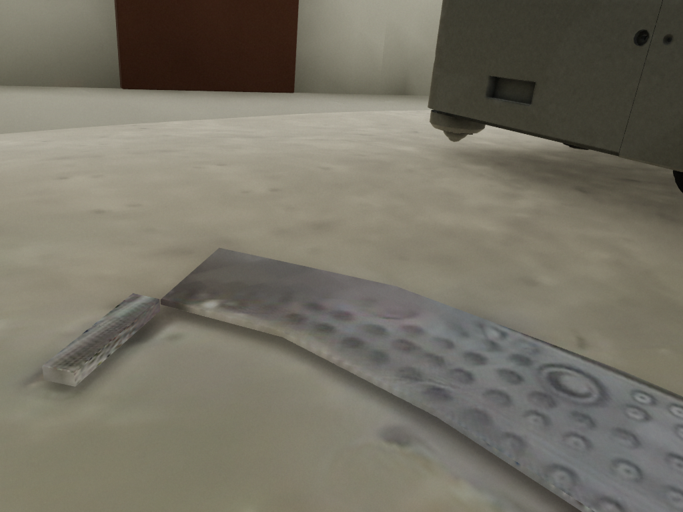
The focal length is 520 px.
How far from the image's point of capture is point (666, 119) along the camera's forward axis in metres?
0.490

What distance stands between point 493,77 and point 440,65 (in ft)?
0.328

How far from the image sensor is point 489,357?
266 millimetres

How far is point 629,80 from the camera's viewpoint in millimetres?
516

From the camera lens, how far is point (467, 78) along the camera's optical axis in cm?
70.5

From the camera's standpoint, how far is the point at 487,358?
265mm

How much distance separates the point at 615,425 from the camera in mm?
225

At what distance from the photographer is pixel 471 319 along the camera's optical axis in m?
0.303

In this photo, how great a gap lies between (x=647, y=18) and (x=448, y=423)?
473 mm

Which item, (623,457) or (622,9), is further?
(622,9)

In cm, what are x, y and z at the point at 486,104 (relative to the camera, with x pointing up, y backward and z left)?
(19.9, -68.1, -19.1)

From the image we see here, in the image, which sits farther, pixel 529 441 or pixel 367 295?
pixel 367 295

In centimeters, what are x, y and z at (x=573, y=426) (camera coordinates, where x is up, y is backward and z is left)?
(-7.3, -22.2, -10.0)

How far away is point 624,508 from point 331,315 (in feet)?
0.529

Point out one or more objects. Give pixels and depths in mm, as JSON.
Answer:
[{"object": "grey bar", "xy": [109, 341], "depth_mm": 244}, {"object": "footboard plate", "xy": [351, 323], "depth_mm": 284}]

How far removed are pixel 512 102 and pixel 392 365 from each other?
50.1 centimetres

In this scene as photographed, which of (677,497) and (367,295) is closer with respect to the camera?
(677,497)

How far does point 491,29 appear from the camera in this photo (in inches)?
25.89
